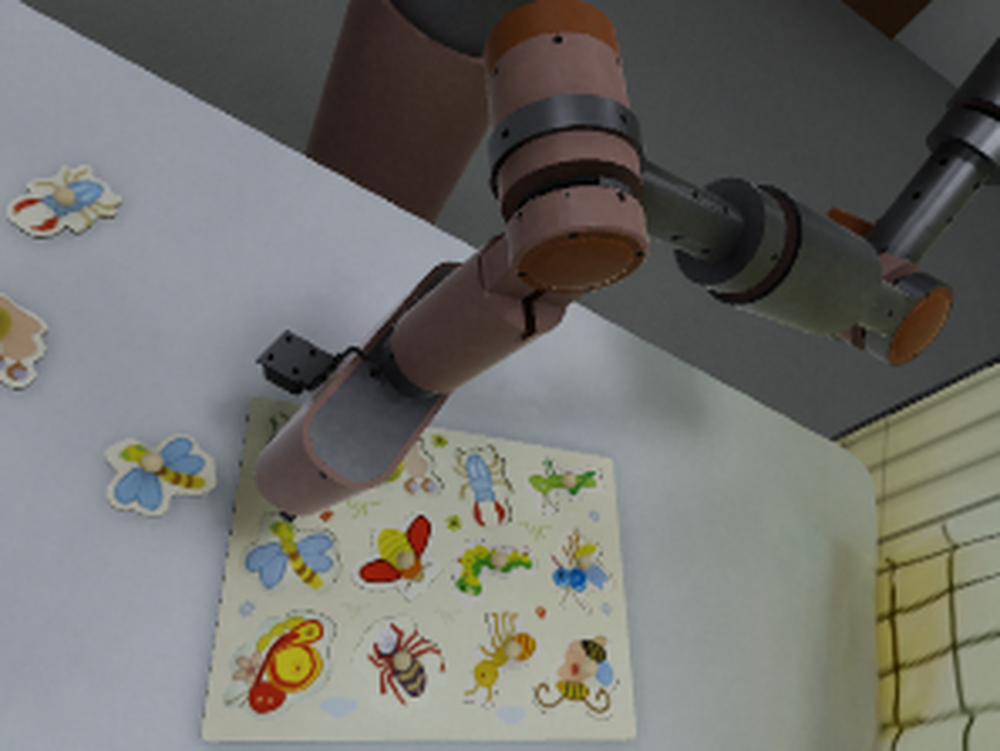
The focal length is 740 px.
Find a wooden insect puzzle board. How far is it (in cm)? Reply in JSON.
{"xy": [308, 621], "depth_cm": 47.6}
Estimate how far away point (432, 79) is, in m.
0.687
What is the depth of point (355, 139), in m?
0.771
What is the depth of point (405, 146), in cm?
76.0
